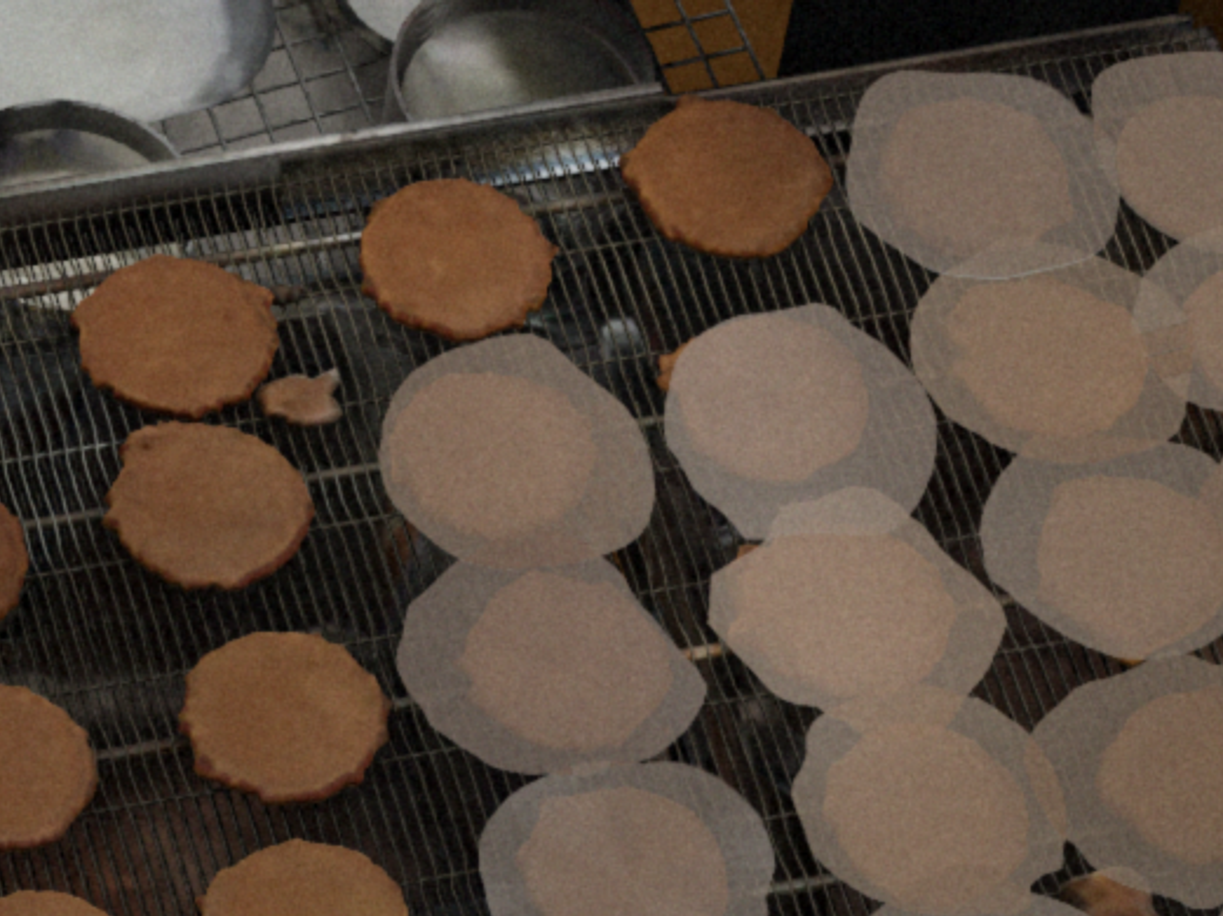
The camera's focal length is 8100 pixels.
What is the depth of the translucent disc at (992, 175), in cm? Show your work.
Actual size ≈ 13.0 cm
Opposite edges: (845, 171), (1117, 179)
Size in pixels = √((1117 − 845)² + (179 − 171)²) = 272 px
Depth = focal length × actual size ÷ size in pixels = 8100 × 13.0 ÷ 272 = 387.1 cm
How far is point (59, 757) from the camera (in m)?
3.601
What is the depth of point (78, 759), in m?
3.601
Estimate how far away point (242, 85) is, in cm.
419.6
